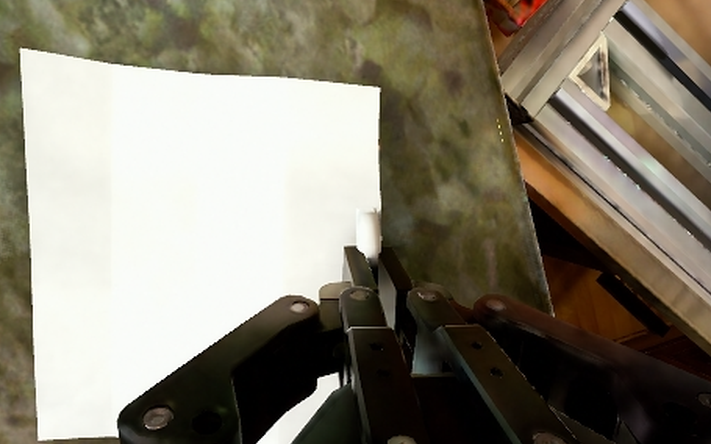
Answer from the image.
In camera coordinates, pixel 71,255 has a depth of 6.9 in.
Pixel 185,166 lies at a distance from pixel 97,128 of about 1.7 in.
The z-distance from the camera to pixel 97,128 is 6.8 in.
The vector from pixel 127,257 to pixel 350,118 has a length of 4.5 in.
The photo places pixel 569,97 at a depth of 12.0 in.
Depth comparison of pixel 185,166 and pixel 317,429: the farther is pixel 185,166.
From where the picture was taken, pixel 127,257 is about 7.0 in away.
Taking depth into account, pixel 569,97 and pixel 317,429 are 11.7 in apart.
